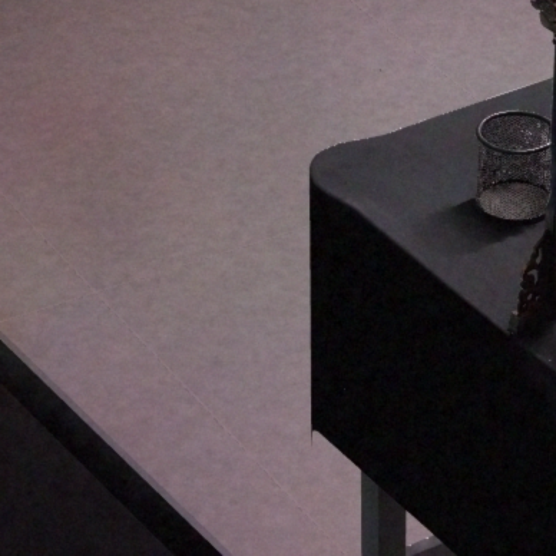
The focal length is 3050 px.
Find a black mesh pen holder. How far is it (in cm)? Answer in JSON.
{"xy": [497, 202], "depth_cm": 333.2}
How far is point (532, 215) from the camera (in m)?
3.310
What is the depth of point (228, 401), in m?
4.302
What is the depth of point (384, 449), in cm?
343.0
